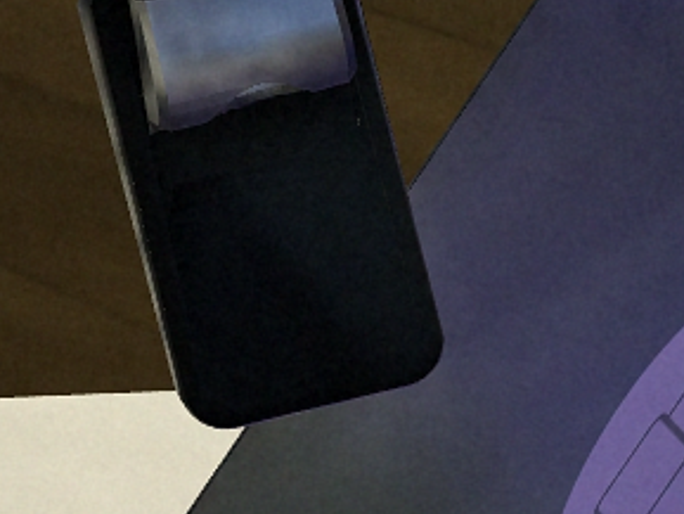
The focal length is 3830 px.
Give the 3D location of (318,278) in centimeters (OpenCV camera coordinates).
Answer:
(-0.2, 0.2, 30.8)

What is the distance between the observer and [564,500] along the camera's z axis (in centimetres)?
43.9

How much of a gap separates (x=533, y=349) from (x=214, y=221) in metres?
0.18

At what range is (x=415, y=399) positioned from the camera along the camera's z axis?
0.52 m

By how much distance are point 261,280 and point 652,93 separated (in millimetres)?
199

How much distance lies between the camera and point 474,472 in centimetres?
47.4

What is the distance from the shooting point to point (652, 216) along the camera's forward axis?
47.0 centimetres

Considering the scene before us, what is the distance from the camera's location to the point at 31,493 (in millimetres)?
877

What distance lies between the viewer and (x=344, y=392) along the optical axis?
31.1cm

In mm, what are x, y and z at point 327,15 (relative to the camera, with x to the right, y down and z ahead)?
(-1, -18, 292)

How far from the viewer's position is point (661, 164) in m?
0.48

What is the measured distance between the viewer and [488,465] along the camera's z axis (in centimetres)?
47.1

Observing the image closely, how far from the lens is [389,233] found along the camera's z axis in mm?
309

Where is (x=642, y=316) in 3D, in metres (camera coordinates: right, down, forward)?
(0.035, 0.007, 0.452)
